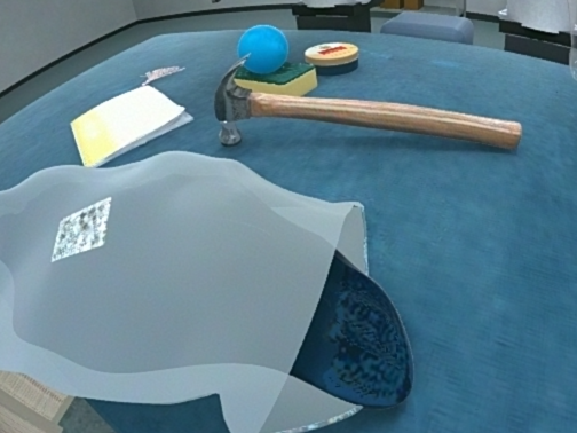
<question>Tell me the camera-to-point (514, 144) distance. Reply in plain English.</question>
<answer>From where the picture was taken, point (514, 144) is about 31.0 cm away.</answer>
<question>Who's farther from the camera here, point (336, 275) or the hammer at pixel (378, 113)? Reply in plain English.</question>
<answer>Of the two, point (336, 275) and the hammer at pixel (378, 113), the farther is the hammer at pixel (378, 113).</answer>
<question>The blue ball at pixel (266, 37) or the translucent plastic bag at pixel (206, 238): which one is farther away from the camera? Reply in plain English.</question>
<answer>Of the blue ball at pixel (266, 37) and the translucent plastic bag at pixel (206, 238), the one with the larger depth is the blue ball.</answer>
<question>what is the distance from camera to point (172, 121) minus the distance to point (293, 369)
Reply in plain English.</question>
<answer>Along the optical axis, point (172, 121) is offset behind point (293, 369) by 29.9 cm.</answer>
